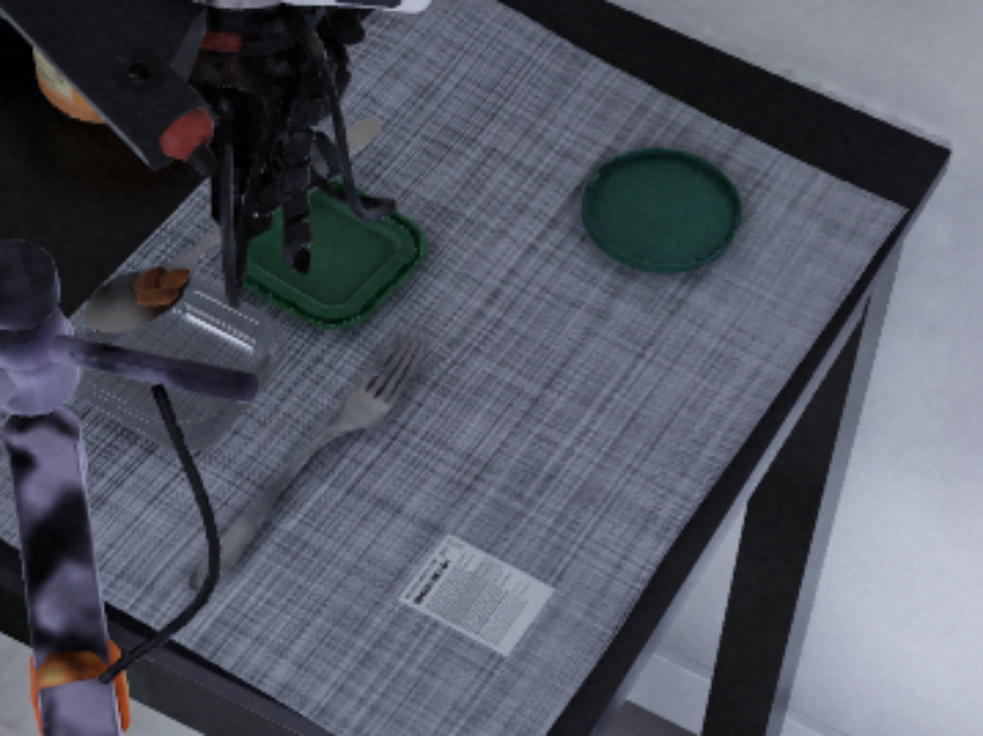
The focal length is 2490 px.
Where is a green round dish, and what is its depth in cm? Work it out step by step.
Pixel: (630, 196)
Edge pixels: (582, 211), (741, 211)
Apparent size = 741 - 582 = 159 px
True size: about 8.8 cm
Distance = focal length * true size / apparent size = 2490 * 8.8 / 159 = 137.8 cm
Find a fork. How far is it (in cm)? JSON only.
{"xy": [369, 407], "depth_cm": 126.6}
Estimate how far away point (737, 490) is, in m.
1.272
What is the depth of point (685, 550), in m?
1.244
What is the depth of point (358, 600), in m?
1.199
